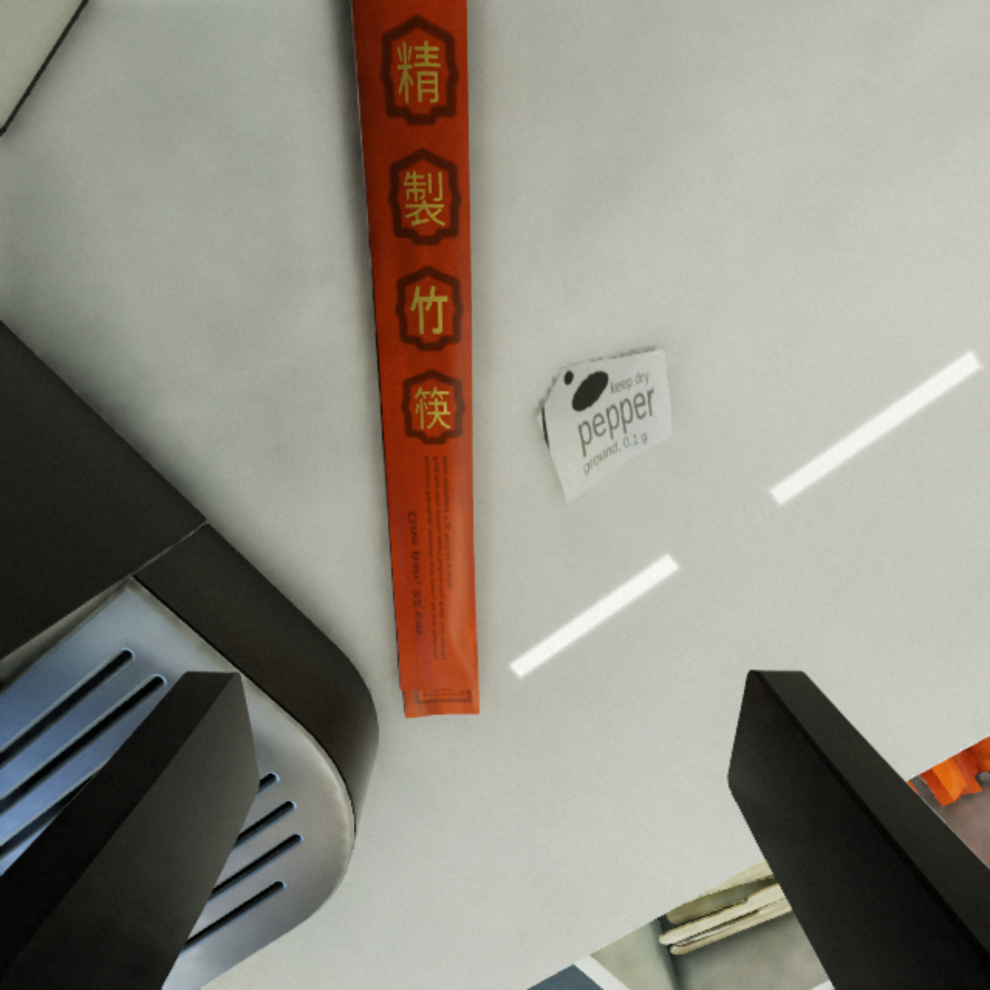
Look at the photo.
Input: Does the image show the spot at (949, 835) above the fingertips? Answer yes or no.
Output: No.
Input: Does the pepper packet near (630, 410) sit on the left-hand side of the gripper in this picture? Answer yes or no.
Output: no
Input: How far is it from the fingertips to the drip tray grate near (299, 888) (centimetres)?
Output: 13.6 centimetres in a straight line.
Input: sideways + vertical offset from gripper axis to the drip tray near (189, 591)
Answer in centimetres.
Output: It's 8.5 centimetres to the left and 1.3 centimetres down.
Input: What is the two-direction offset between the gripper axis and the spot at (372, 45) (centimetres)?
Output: The alignment correction needed for the spot at (372, 45) in the tool frame is 3.0 centimetres to the left and 11.9 centimetres up.
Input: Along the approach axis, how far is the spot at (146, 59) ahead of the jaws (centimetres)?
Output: Around 8.6 centimetres to go.
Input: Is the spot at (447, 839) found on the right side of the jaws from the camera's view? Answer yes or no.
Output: no
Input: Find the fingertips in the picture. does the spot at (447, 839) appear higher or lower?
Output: In the picture, the spot at (447, 839) appears lower than the fingertips.
